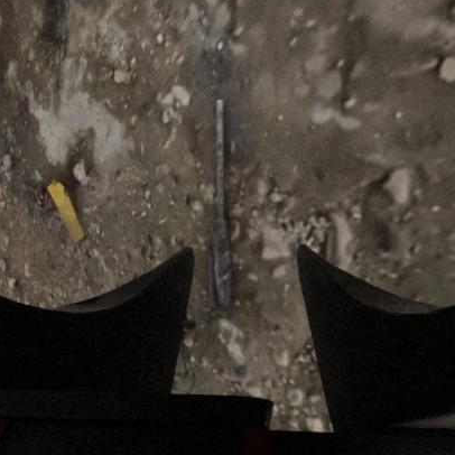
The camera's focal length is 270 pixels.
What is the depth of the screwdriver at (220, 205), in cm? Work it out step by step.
True size ≈ 24.8 cm
Endpoints: (220, 100), (220, 312)
Apparent size = 312 - 100 = 212 px
Depth = focal length · true size / apparent size = 270 · 24.8 / 212 = 31.6 cm
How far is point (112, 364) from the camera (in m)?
0.07
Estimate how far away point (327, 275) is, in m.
0.10
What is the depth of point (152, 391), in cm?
9.6
